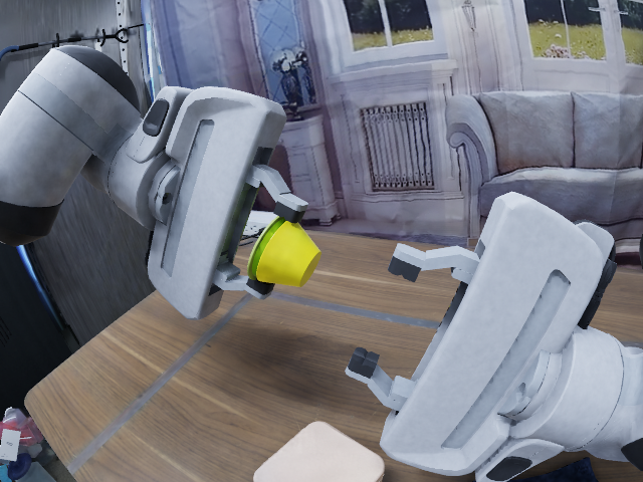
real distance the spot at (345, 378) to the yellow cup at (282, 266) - 26 centimeters
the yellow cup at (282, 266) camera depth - 22 centimeters
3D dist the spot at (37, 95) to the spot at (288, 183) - 66 centimeters
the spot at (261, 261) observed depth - 22 centimeters
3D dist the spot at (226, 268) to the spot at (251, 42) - 62 centimeters
